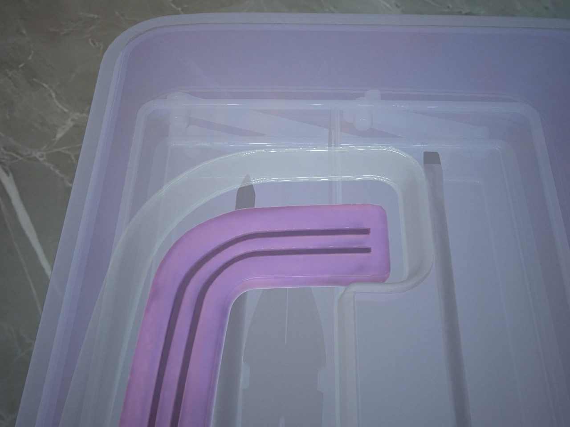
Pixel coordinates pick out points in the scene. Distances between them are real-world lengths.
Q: dist point (41, 69) to point (139, 412)?
A: Around 26 cm, point to point.
Q: Which one is closer to the lens, point (37, 237) or point (202, 349), in this image?
A: I'd say point (202, 349).
Q: Depth comparison between point (168, 367) and point (41, 69): which is farther?
A: Point (41, 69).
